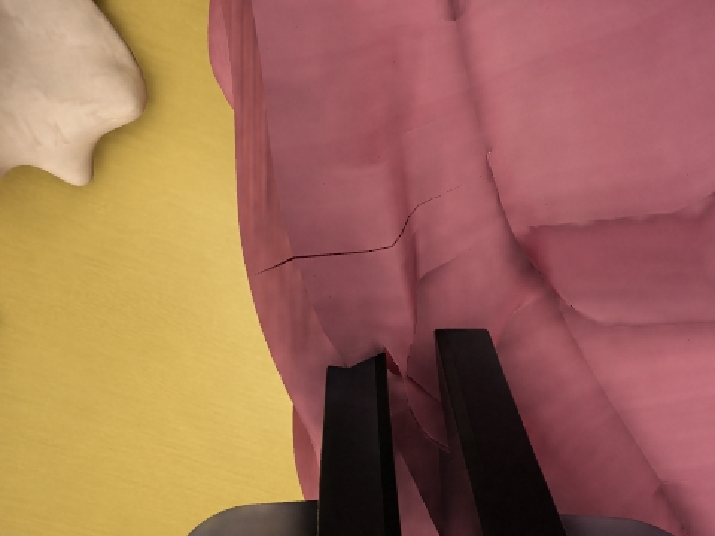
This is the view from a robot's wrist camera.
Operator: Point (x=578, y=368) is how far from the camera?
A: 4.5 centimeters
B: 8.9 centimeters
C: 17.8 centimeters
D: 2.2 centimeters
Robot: B
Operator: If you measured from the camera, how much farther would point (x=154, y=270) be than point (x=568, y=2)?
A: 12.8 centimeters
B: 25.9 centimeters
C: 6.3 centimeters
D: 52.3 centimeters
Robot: B
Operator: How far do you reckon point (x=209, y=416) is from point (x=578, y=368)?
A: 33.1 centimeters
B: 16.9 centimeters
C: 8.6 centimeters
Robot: A
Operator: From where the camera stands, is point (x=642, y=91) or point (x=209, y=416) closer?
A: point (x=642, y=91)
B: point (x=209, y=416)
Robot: A
